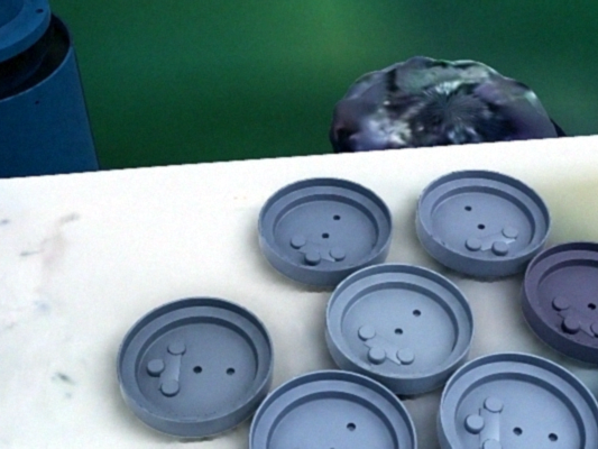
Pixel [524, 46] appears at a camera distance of 1.905 meters.
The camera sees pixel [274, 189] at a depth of 0.457 meters.
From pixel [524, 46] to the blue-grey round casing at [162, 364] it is 1.689 meters.
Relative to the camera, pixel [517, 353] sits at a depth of 0.365 meters.
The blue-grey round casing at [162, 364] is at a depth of 0.369 meters.
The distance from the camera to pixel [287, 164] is 0.471 meters.
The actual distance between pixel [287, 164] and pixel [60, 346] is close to 0.155 meters.
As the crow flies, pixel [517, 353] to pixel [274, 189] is 0.156 meters.
